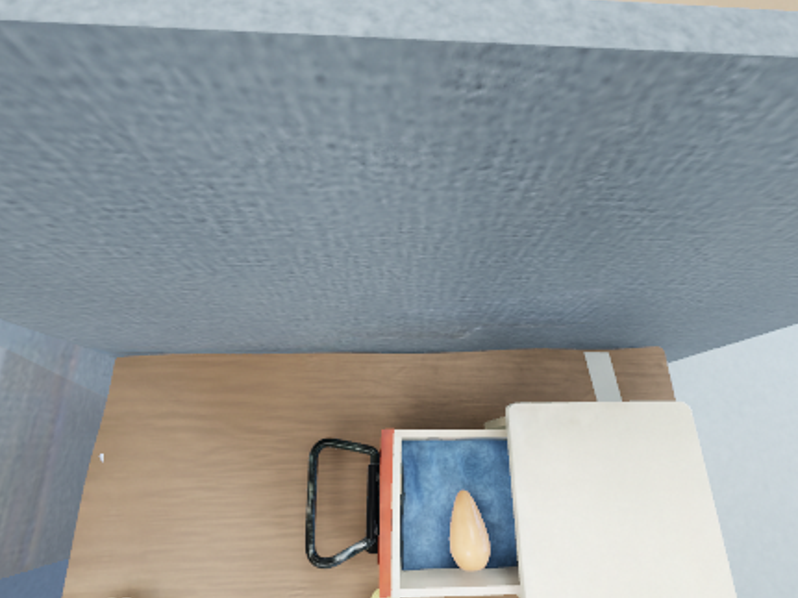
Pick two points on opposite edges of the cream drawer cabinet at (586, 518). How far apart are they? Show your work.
True size ≈ 15.2 cm
Opposite edges: (516, 532), (712, 495)
Size in pixels = √((712 - 516)² + (532 - 495)²) = 199 px
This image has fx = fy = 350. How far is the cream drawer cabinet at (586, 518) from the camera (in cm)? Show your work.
Distance = focal length · true size / size in pixels = 350 · 15.2 / 199 = 26.7 cm
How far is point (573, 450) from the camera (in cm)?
26.6
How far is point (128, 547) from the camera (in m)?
0.32
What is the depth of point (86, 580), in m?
0.31
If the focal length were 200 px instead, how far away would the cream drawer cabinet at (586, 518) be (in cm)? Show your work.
Distance = focal length · true size / size in pixels = 200 · 15.2 / 199 = 15.3 cm
